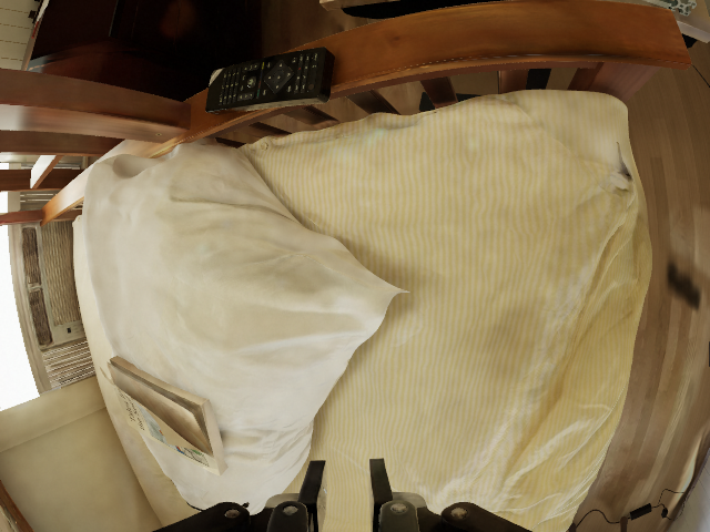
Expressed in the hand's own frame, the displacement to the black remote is 8 centimeters left, 30 centimeters up and 12 centimeters forward.
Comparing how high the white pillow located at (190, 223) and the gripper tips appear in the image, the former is higher.
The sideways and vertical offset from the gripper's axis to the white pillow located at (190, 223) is 18 centimeters left and 16 centimeters up.
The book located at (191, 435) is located 31 centimeters from the end effector's fingertips.
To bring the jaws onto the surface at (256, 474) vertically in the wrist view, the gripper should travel 18 centimeters down.
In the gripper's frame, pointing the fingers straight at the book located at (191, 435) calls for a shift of 20 centimeters left and 9 centimeters down.
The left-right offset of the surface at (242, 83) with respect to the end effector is 12 centimeters left.
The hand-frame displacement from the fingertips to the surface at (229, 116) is 14 centimeters left, 29 centimeters up and 18 centimeters forward.
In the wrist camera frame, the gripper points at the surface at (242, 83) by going up.
